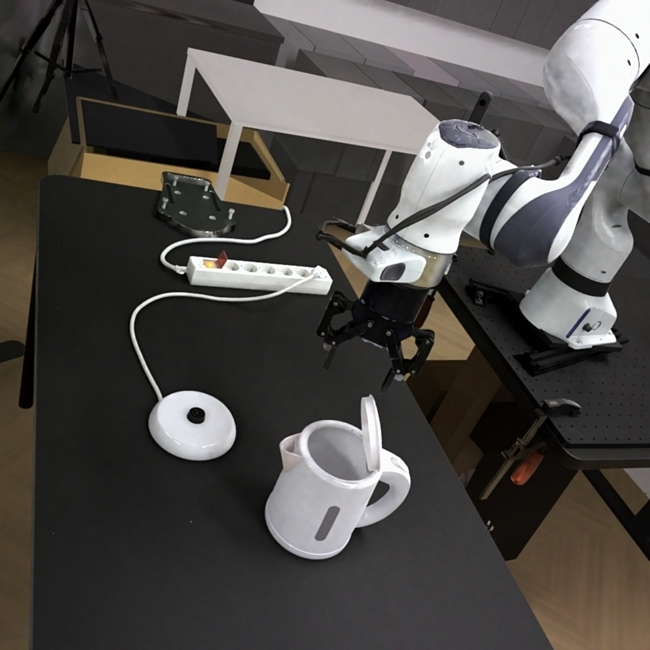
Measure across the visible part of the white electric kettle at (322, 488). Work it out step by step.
True size: about 20.7 cm
Opposite edges: (265, 518), (393, 453)
Apparent size = sqrt((393 - 265)^2 + (518 - 453)^2) = 144 px
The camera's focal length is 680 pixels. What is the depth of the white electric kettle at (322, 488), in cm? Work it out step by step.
Distance = focal length * true size / apparent size = 680 * 20.7 / 144 = 97.8 cm
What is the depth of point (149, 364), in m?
1.169
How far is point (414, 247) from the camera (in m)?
0.761
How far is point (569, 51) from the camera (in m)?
0.843
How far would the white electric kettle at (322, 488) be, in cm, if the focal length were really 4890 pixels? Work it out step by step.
Distance = focal length * true size / apparent size = 4890 * 20.7 / 144 = 702.9 cm
